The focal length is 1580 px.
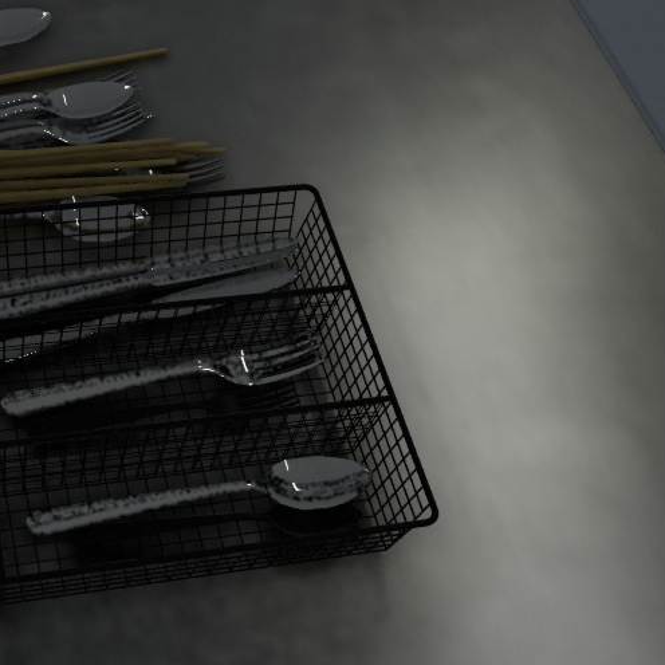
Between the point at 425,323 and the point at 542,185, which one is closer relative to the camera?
the point at 425,323

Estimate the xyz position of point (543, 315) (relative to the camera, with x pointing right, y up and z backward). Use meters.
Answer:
(0.135, 0.011, -1.018)

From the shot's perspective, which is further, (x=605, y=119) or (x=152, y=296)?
(x=605, y=119)

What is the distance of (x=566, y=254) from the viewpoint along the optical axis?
1059 millimetres

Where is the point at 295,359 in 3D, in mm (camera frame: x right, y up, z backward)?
(-23, -17, -962)

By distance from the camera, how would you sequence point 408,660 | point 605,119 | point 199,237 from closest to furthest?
point 408,660 < point 199,237 < point 605,119

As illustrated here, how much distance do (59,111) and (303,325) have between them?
0.234 meters

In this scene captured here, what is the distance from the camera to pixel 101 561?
0.840 meters

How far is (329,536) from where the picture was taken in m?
0.814

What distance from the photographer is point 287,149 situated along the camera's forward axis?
1089 millimetres

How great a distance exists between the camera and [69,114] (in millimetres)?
1062

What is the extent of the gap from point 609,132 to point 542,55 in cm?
9.2

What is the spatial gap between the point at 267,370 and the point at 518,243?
21.9 cm

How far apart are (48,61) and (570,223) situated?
0.385 m

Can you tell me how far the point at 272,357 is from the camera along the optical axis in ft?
3.119

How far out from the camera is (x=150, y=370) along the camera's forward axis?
0.913 m

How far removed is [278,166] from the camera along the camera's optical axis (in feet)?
3.529

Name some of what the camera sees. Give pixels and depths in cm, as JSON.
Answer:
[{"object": "silver spoon", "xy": [333, 475], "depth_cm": 89.7}]
